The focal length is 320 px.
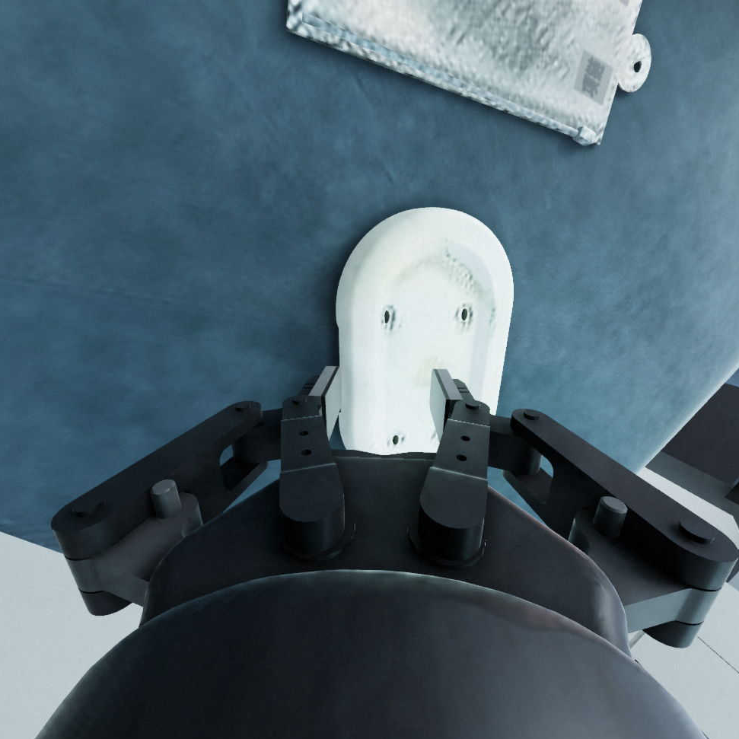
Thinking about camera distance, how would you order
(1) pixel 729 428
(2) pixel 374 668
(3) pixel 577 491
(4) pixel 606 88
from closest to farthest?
1. (2) pixel 374 668
2. (3) pixel 577 491
3. (4) pixel 606 88
4. (1) pixel 729 428

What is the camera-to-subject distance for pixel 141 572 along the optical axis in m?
0.063

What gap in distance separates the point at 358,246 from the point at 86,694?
0.518ft

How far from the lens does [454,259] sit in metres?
0.166

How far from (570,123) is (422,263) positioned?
117 millimetres

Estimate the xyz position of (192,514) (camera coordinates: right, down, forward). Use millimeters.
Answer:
(-42, 34, 77)

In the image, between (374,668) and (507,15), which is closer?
(374,668)

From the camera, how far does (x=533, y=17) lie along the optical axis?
14.8 centimetres

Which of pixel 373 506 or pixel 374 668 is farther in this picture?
pixel 373 506

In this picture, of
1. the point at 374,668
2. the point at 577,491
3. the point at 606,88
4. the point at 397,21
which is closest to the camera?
the point at 374,668

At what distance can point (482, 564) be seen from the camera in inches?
2.23

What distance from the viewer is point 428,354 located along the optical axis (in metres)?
0.181

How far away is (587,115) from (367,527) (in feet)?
0.782

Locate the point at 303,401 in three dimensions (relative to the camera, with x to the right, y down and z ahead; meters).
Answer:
(-0.023, 0.011, 0.113)

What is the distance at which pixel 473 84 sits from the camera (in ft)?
0.490

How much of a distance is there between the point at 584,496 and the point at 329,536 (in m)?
0.065

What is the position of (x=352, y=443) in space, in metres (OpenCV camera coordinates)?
(-0.009, 0.042, 0.180)

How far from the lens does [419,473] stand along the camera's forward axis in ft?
0.261

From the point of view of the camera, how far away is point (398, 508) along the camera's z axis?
0.069 metres

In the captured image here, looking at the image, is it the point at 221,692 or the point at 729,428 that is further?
the point at 729,428

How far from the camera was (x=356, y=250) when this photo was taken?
15.6cm

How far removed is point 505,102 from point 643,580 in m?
0.200

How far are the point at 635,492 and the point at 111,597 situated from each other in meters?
0.119
